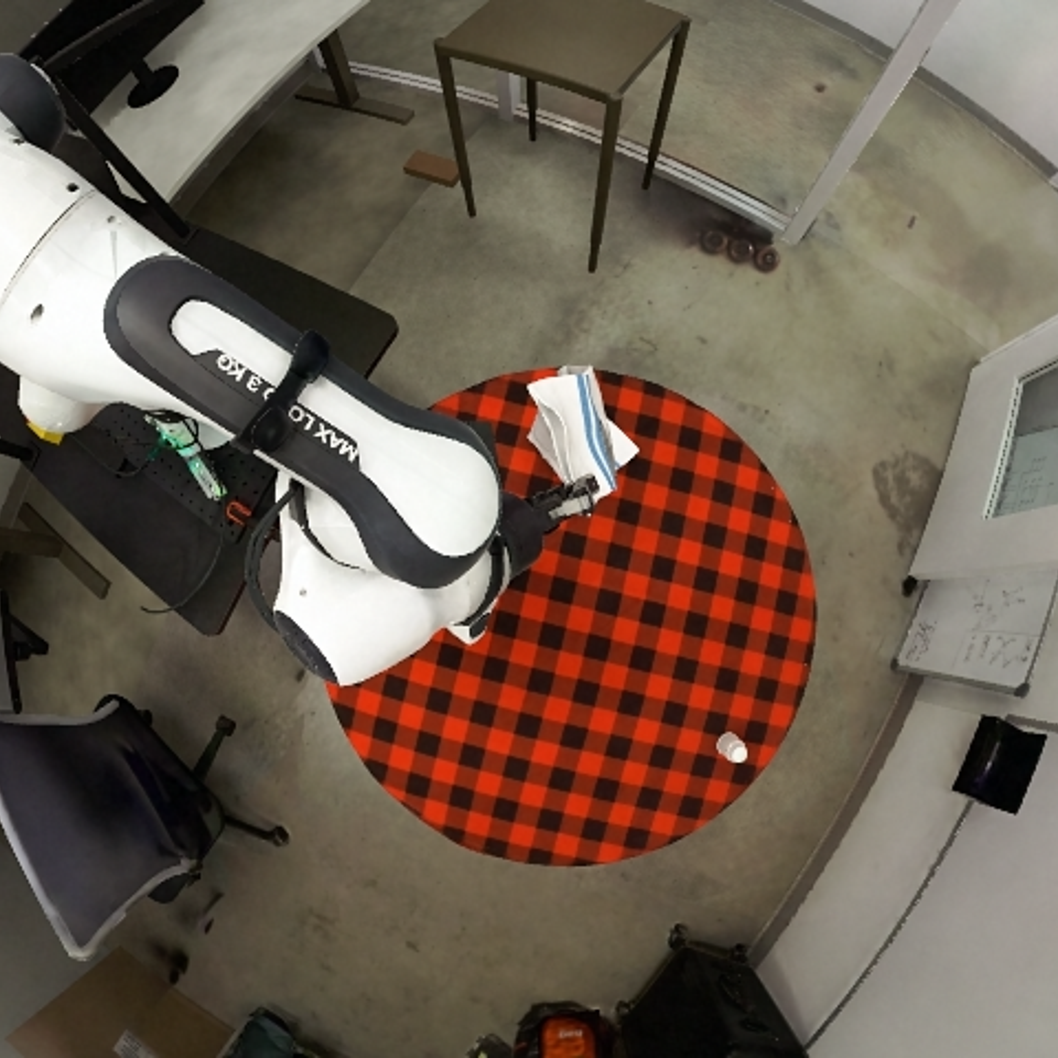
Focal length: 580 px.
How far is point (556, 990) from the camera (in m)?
1.56
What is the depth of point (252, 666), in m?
1.70
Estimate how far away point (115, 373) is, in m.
0.22
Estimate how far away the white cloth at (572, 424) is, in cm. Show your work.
Real size ≈ 14.0 cm
Endpoints: (547, 379), (610, 493)
Size in the image = √((610 − 547)² + (493 − 379)²) = 130 px
Distance = focal length × real size / size in the image = 580 × 14.0 / 130 = 62.5 cm
